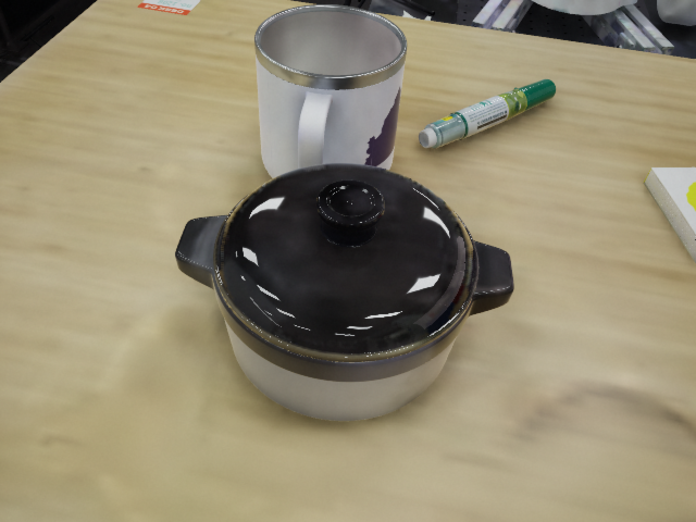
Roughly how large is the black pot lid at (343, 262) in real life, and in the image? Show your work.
True span ≈ 12.0 cm
Endpoints: (213, 262), (478, 262)
Span in the image = 478 - 213 = 265 px
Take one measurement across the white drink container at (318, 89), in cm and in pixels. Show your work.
True span ≈ 8.5 cm
Endpoints: (257, 93), (402, 84)
Span in the image = √((402 - 257)² + (93 - 84)²) = 145 px
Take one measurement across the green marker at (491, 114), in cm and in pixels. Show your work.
True span ≈ 2.0 cm
Endpoints: (485, 100), (495, 124)
Span in the image = √((495 - 485)² + (124 - 100)²) = 26 px
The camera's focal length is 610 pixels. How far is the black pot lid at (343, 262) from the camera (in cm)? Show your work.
Distance from the camera = focal length × true span / span in the image = 610 × 12.0 / 265 = 27.6 cm
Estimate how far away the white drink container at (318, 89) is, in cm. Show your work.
Distance from the camera = focal length × true span / span in the image = 610 × 8.5 / 145 = 35.8 cm
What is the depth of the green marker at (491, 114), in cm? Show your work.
Distance from the camera = focal length × true span / span in the image = 610 × 2.0 / 26 = 46.9 cm
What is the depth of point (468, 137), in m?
0.46
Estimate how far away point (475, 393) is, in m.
0.31
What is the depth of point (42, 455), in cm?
27.3
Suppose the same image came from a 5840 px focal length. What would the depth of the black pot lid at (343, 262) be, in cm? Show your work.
Distance from the camera = focal length × true span / span in the image = 5840 × 12.0 / 265 = 264.5 cm
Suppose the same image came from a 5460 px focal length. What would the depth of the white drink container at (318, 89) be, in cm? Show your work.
Distance from the camera = focal length × true span / span in the image = 5460 × 8.5 / 145 = 320.1 cm
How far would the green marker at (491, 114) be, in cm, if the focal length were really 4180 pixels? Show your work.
Distance from the camera = focal length × true span / span in the image = 4180 × 2.0 / 26 = 321.5 cm
